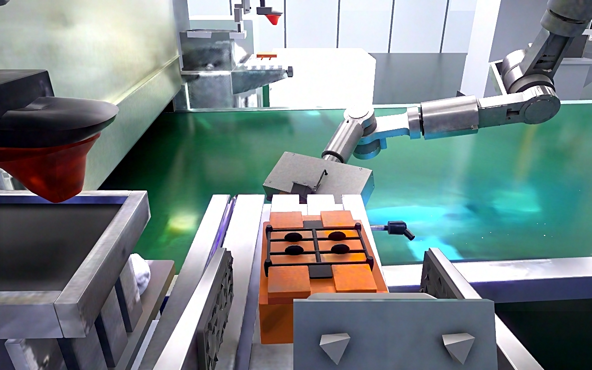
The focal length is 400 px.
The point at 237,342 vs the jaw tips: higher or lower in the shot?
Lower
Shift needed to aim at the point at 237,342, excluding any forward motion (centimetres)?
left 4.6; down 6.8
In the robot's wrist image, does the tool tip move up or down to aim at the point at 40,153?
up
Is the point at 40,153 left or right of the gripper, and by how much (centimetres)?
left 14.0
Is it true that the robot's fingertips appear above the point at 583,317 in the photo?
Yes
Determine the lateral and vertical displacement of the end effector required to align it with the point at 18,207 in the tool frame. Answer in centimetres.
left 20.5; down 1.1
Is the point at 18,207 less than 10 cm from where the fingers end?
No
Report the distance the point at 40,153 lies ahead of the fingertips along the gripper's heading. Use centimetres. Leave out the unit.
4.4
